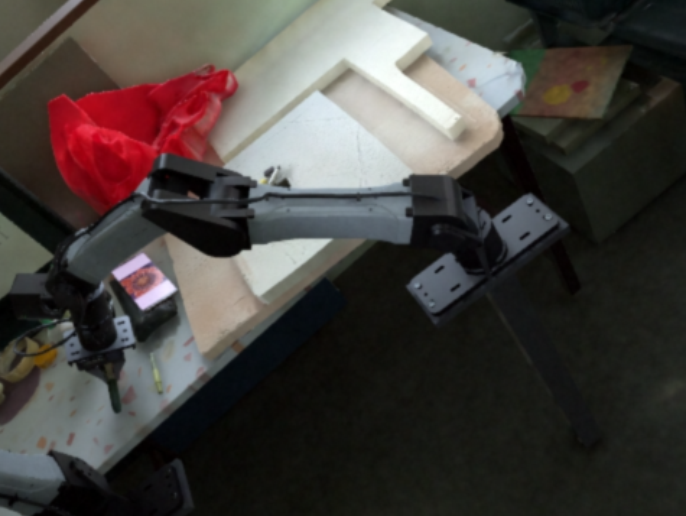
<question>Please give distance of the large white foam slab at (x=272, y=96) from the smartphone at (x=146, y=292). Report lengths in m. Just the number.</question>
<answer>0.45</answer>
<question>I'd like to know the distance between point (x=478, y=330) and point (x=510, y=45). Report lengths in m. Just the number.</question>
<answer>0.77</answer>
<question>Of the smartphone at (x=146, y=292) and point (x=179, y=59), which sits deeper in the scene?</question>
<answer>point (x=179, y=59)</answer>
<question>Please tell me the depth of point (x=44, y=503) as seen from the camera. Report lengths in m. Just the number.</question>
<answer>0.79</answer>
<question>Depth check: is point (x=291, y=447) in front of the large white foam slab at (x=272, y=96) from the camera's point of view?</question>
<answer>No</answer>
<question>Say whether point (x=215, y=463) sits closer to the lens than point (x=168, y=346) does.</question>
<answer>No</answer>
<question>Looking at this photo, what's the depth of point (x=478, y=330), in m? Just the number.</question>
<answer>1.59</answer>
